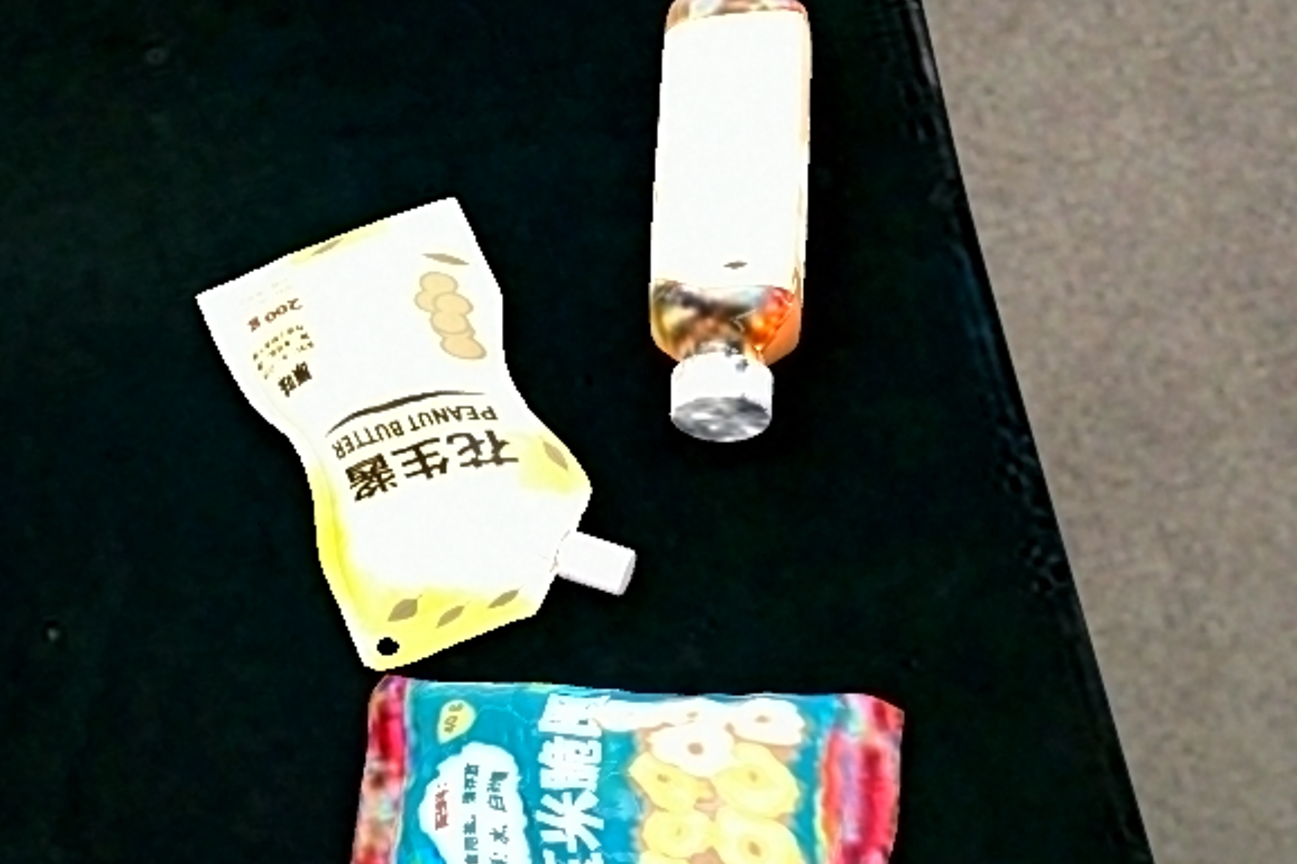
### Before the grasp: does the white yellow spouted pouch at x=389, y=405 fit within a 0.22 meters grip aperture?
yep

